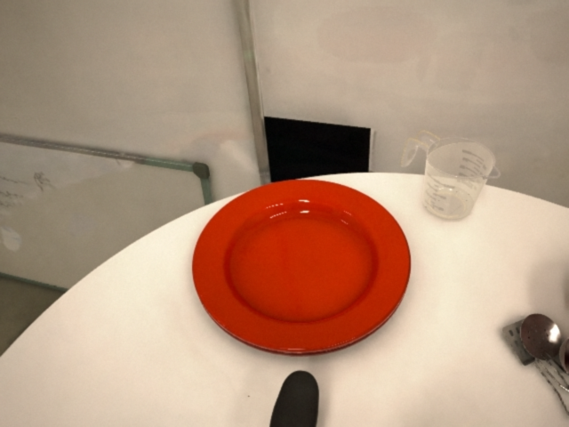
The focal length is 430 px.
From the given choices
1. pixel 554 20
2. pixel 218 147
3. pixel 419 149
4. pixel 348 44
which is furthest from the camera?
pixel 218 147

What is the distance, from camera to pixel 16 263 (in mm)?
1442

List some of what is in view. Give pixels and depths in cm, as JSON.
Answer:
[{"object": "metal kitchen utensil", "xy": [550, 348], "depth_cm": 44.5}, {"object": "red plate", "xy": [348, 263], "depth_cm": 52.6}, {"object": "clear plastic cup", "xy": [459, 188], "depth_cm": 53.0}]

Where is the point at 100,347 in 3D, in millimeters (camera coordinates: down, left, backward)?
(149, 206, -482)

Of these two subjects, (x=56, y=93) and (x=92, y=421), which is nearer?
(x=92, y=421)

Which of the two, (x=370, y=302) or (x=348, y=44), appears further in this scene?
(x=348, y=44)

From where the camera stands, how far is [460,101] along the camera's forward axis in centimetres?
67.1

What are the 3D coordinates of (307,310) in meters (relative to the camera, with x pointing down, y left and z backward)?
(0.109, -0.025, -0.485)

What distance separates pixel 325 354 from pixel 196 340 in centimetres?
14.4

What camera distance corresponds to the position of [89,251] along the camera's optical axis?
1268 mm

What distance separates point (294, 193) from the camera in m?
0.60

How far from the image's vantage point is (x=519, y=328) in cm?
45.7

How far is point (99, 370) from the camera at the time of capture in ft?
1.52

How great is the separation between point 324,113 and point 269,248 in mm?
314

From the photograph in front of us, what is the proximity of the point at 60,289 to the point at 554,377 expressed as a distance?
1.46 m

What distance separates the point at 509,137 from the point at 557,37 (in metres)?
0.16

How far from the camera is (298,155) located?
2.737 ft

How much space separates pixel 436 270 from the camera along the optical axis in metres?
0.53
